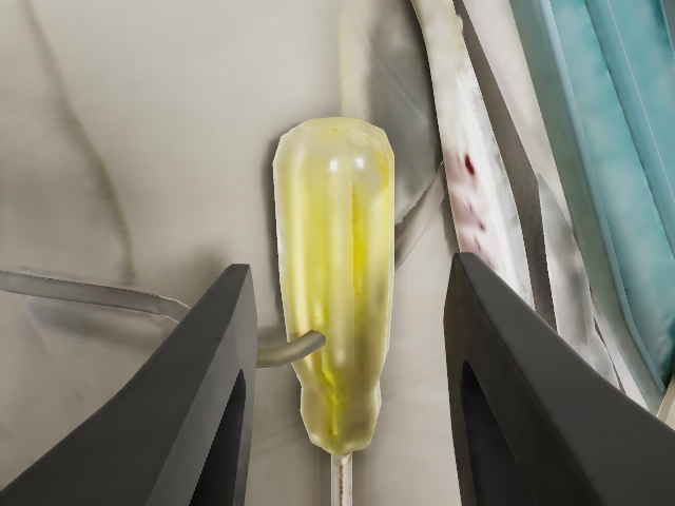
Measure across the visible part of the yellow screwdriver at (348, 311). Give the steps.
True size ≈ 1.9 cm
Edges: (283, 311), (391, 311)
Size in pixels = 391 - 283 = 108 px
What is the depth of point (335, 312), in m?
0.105
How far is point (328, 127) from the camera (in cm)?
10.0
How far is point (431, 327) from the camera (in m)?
0.134
